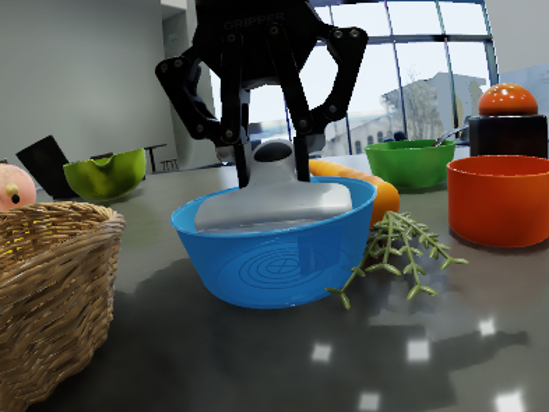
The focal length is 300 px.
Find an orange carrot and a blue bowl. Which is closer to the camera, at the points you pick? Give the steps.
Orange carrot: at (387, 207), depth ~ 19.7 cm
Blue bowl: at (316, 264), depth ~ 12.6 cm
Depths: 12.6 < 19.7
Answer: blue bowl
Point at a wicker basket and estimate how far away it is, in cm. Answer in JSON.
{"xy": [13, 344], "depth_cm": 5.1}
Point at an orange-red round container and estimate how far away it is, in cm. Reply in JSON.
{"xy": [502, 215], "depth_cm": 14.4}
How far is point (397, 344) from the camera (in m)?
0.099
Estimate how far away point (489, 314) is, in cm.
9.9
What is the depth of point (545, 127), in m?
0.243
